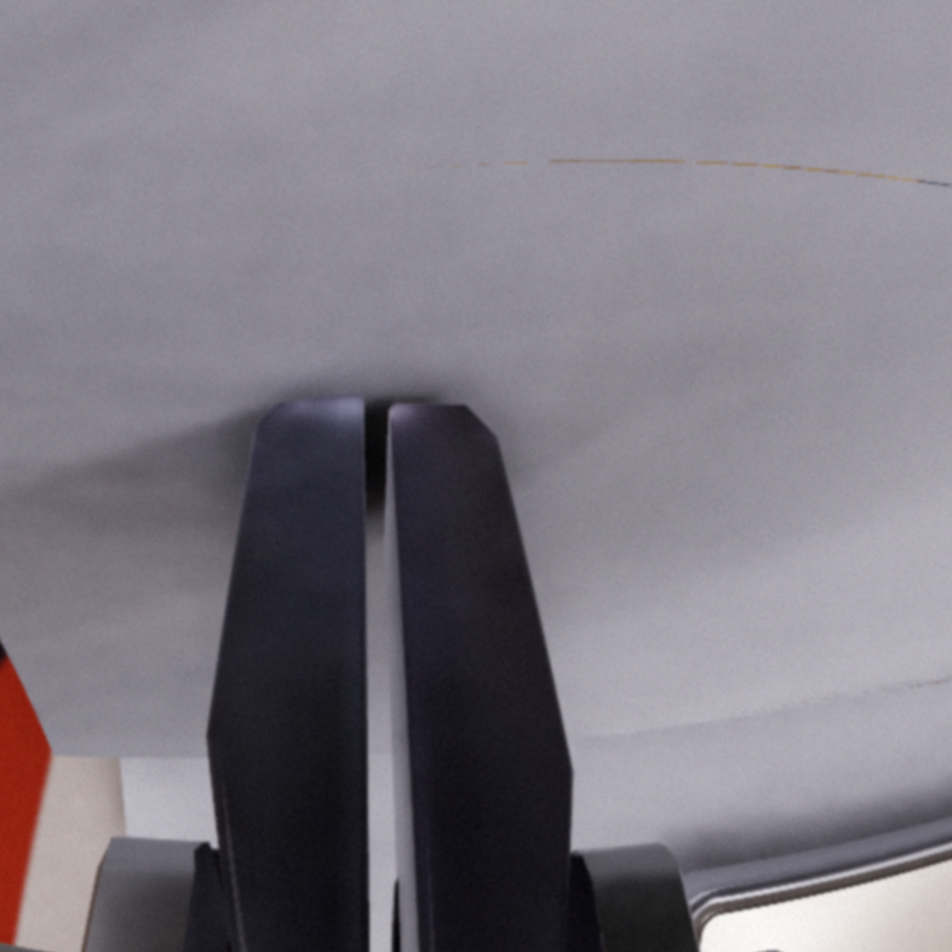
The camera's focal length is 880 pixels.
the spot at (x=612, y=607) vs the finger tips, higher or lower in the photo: lower
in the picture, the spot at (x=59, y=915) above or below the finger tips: below
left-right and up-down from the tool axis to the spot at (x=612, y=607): 31mm to the right, 28mm down
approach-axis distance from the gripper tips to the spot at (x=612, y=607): 10mm
